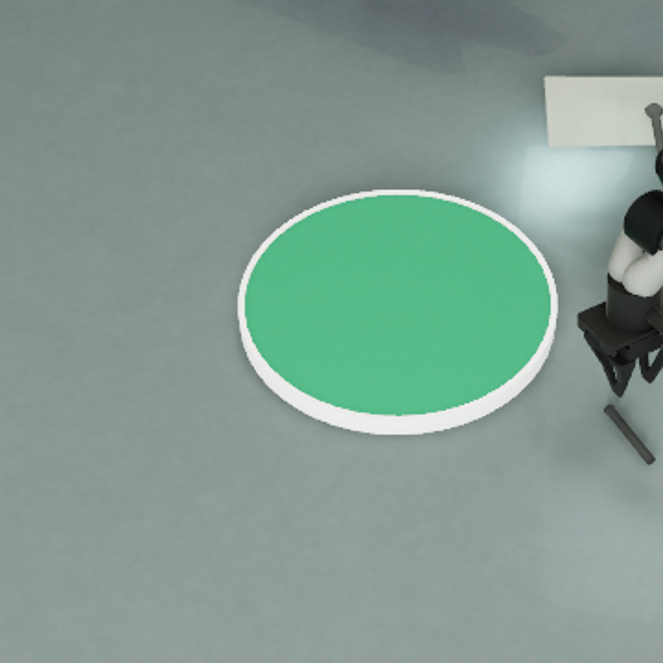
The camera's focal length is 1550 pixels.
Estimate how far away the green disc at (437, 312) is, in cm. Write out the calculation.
Actual size ≈ 37.3 cm
Endpoints: (237, 312), (557, 312)
Size in pixels = 557 − 237 = 320 px
Depth = focal length × actual size / size in pixels = 1550 × 37.3 / 320 = 180.7 cm
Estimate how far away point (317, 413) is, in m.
1.714
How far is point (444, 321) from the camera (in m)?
1.789
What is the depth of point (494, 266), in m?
1.849
